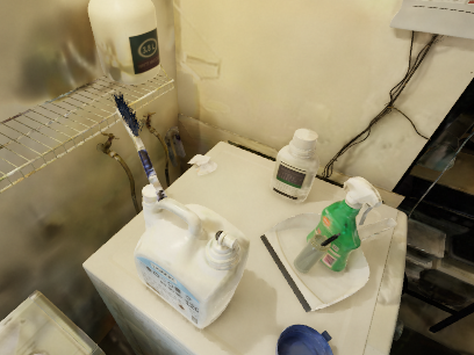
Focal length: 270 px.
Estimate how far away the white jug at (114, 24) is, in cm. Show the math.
Real size ≈ 17.2 cm
Edge pixels: (92, 30), (155, 14)
Size in pixels = √((155 − 92)² + (30 − 14)²) = 65 px
Distance from the camera = focal length × real size ÷ size in pixels = 270 × 17.2 ÷ 65 = 71.4 cm
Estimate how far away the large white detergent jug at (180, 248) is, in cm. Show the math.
Real size ≈ 22.7 cm
Edge pixels: (145, 220), (234, 291)
Size in pixels = √((234 − 145)² + (291 − 220)²) = 114 px
Distance from the camera = focal length × real size ÷ size in pixels = 270 × 22.7 ÷ 114 = 53.8 cm
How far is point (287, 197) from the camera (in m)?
0.86
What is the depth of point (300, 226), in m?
0.79
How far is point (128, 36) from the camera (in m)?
0.70
